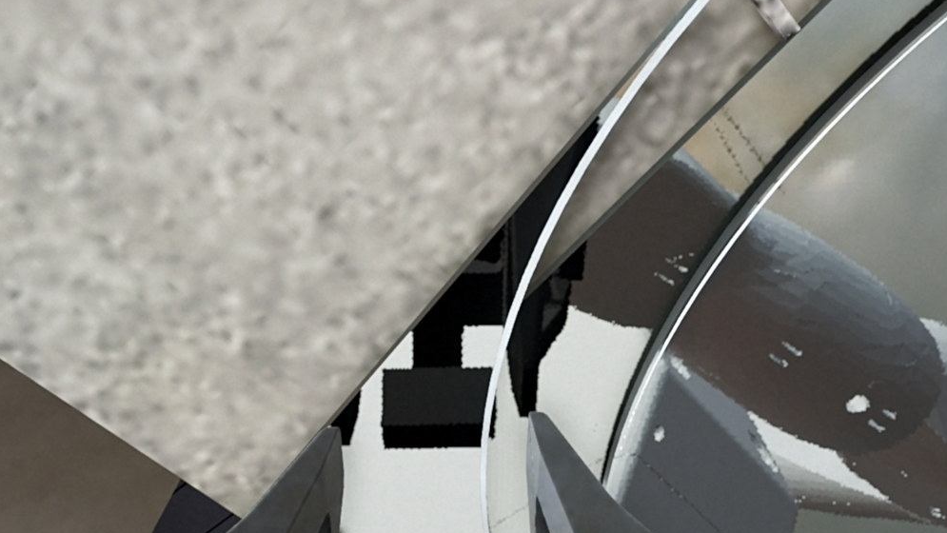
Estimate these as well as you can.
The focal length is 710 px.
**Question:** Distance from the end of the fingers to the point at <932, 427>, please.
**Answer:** 3.8 inches

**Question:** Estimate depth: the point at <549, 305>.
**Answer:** 5.0 inches

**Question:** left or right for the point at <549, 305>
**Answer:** Right

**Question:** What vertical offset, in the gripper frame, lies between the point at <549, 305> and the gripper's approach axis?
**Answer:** Up: 1.1 inches

